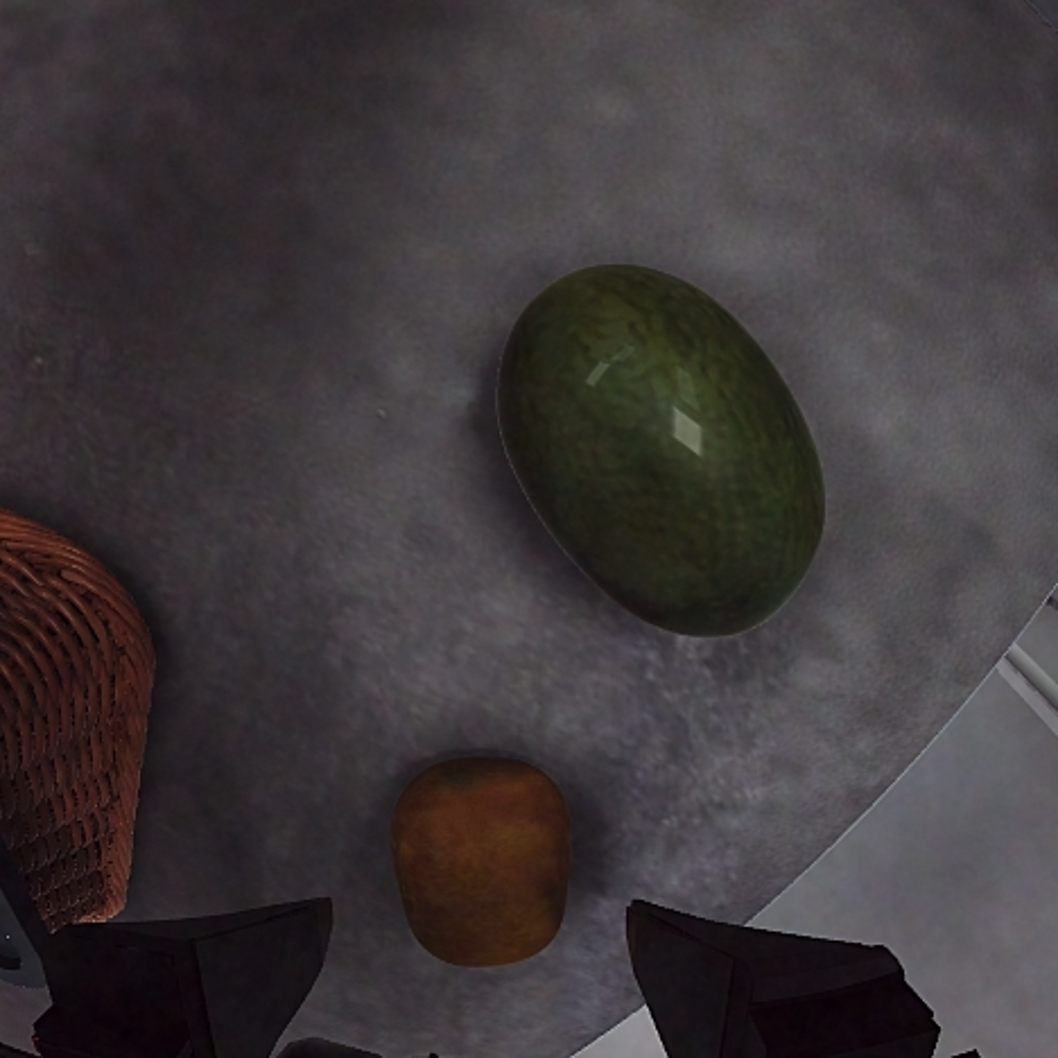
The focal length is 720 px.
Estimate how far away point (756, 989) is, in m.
0.092
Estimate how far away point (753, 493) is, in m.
0.123
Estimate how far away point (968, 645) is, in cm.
20.2
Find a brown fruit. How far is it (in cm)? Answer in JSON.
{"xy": [491, 907], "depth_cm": 18.1}
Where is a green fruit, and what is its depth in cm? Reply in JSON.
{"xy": [625, 430], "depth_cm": 12.2}
